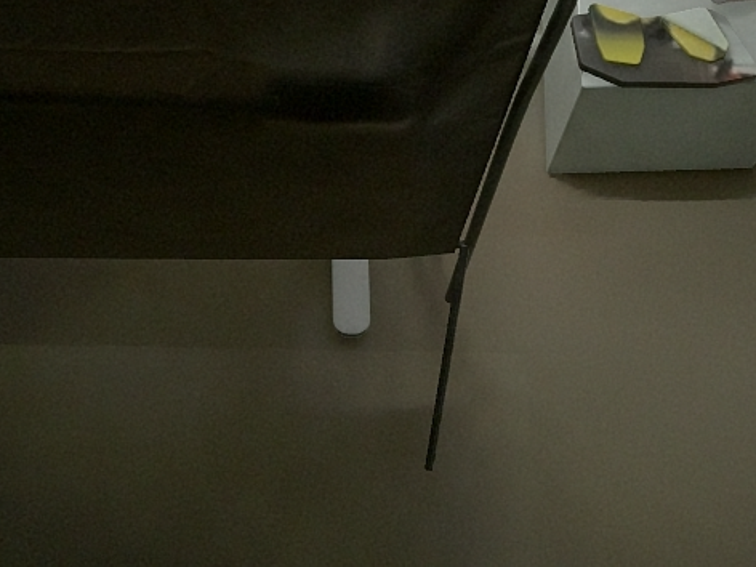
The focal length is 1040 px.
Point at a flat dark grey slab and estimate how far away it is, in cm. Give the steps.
Location: (686, 61)
Opposite edges: (573, 44), (747, 51)
Size in the image = √((747 − 573)² + (51 − 44)²) = 174 px
Physical size ≈ 32.4 cm
Depth = focal length × physical size / size in the image = 1040 × 32.4 / 174 = 193.7 cm
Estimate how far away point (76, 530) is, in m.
1.84
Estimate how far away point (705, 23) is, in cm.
194.7
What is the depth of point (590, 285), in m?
2.09
